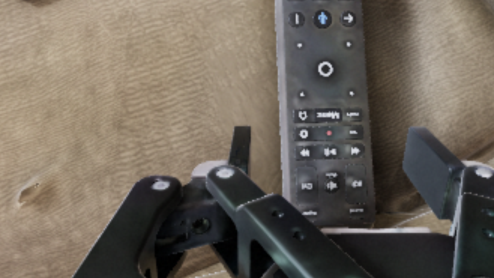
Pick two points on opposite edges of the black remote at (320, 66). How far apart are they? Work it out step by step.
Real size ≈ 4.6 cm
Opposite edges: (278, 68), (366, 64)
Apparent size = √((366 − 278)² + (68 − 64)²) = 88 px
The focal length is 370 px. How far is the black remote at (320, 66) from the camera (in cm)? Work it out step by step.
Distance from the camera = focal length × real size / apparent size = 370 × 4.6 / 88 = 19.3 cm
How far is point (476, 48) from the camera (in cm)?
22.1
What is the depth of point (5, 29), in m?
0.223
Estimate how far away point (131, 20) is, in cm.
22.0
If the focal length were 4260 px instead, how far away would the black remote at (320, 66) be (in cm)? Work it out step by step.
Distance from the camera = focal length × real size / apparent size = 4260 × 4.6 / 88 = 222.7 cm
